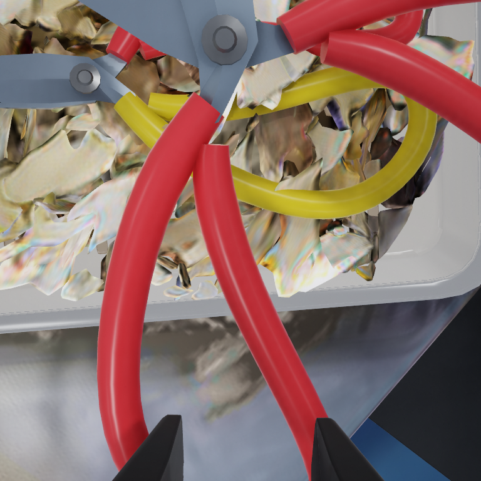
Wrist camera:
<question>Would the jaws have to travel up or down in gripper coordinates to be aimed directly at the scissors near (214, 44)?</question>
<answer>up</answer>
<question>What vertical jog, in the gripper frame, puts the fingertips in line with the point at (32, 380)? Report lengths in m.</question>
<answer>down 0.099</answer>
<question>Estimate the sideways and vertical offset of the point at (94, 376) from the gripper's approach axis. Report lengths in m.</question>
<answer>left 0.073; down 0.097</answer>
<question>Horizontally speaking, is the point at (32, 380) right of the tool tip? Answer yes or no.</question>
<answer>No</answer>
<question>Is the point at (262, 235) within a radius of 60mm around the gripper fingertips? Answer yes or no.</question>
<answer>No</answer>
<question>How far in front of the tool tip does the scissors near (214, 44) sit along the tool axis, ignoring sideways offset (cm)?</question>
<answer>3.3</answer>
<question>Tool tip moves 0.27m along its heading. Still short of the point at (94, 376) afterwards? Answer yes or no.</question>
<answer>No</answer>
